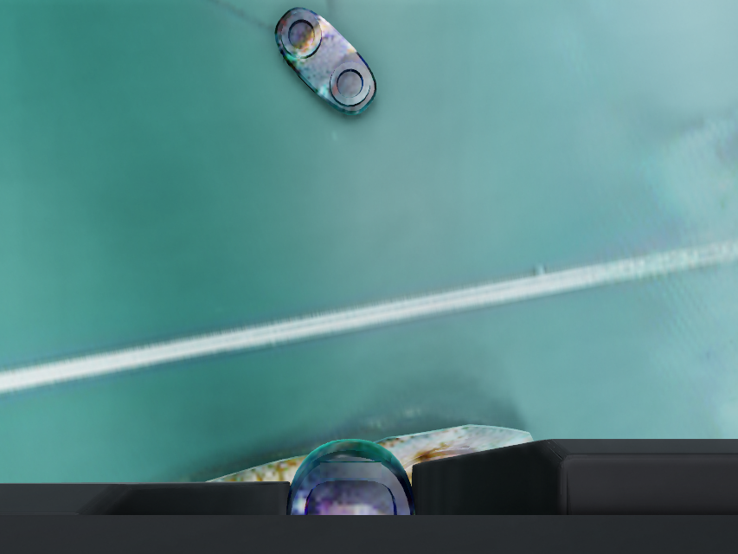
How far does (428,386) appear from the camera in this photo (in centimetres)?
17.9

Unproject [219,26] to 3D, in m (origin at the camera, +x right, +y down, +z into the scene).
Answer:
(-0.044, -0.074, 0.166)

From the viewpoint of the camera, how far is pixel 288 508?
0.103m

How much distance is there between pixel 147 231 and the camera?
173 millimetres

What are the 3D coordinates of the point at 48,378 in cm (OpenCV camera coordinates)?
(-10.1, 3.2, 17.8)

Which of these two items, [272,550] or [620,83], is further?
[620,83]

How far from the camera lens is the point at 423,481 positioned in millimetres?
91

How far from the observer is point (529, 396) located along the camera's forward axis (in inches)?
7.10

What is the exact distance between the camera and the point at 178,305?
17.5 cm

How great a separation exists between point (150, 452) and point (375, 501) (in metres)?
0.105

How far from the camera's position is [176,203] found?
0.564 ft

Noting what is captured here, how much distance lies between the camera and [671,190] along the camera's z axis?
0.569ft

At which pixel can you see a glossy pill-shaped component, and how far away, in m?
(356, 91), 0.165 m

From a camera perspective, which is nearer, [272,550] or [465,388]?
[272,550]

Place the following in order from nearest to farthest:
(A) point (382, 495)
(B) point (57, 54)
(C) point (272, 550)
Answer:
1. (C) point (272, 550)
2. (A) point (382, 495)
3. (B) point (57, 54)

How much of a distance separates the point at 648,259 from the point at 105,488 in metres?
0.173

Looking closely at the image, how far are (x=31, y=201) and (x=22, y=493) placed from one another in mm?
159

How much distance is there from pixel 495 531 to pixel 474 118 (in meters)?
0.152
